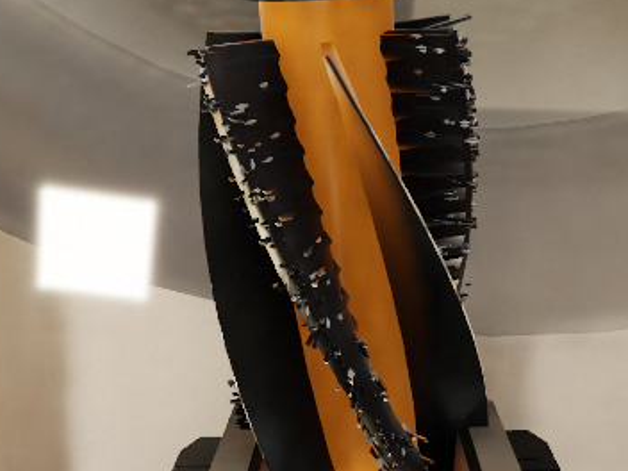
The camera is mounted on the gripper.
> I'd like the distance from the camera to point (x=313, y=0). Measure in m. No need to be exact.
The camera sees point (x=313, y=0) at a depth of 0.11 m.
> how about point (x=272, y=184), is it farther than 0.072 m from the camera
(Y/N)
Y
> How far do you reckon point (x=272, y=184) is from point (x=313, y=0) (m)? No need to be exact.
The direct distance between point (x=272, y=184) and point (x=313, y=0) works out to 0.02 m.
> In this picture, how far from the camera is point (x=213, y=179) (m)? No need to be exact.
Point (x=213, y=179) sits 0.13 m from the camera.
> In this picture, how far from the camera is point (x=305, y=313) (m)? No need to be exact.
From the viewpoint of this photo, point (x=305, y=313) is 0.12 m away.
